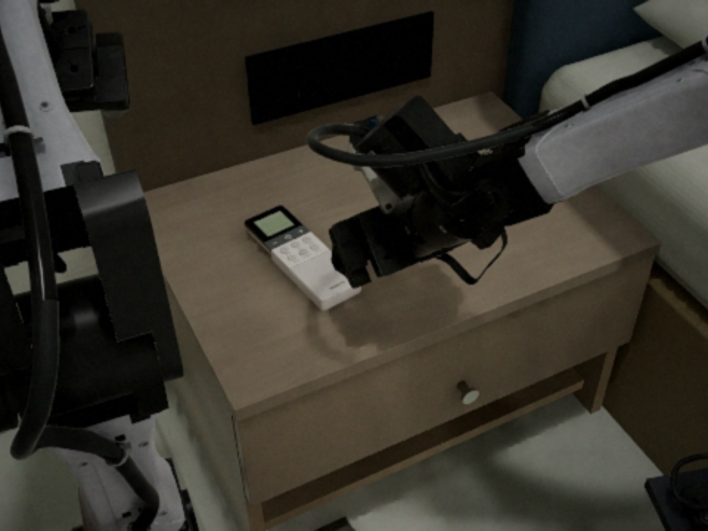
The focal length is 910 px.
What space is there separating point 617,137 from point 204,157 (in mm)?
643

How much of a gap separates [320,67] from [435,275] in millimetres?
310

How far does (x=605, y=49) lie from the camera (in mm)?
1277

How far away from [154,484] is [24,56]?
0.866 ft

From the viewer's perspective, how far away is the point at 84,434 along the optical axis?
1.421 feet

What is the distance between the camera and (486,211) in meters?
0.705

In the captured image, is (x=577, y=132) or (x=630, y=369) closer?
(x=577, y=132)

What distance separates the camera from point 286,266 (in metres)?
1.018

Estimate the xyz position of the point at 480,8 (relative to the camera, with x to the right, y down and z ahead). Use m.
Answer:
(0.169, -0.344, 1.208)

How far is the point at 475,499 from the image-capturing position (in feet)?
3.980

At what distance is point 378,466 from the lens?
47.08 inches

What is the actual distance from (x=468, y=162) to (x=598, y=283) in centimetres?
38.3

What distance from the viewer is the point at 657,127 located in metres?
0.613

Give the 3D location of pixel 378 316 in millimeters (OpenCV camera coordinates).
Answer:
(27, 55, 984)

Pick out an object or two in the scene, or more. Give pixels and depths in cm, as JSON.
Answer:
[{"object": "bedside drawer", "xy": [297, 429], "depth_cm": 96.7}, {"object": "black wall panel", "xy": [295, 77], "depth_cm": 113.4}]

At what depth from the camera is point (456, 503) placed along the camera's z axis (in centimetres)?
120.9

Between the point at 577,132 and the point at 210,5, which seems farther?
the point at 210,5

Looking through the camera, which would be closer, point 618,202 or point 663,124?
point 663,124
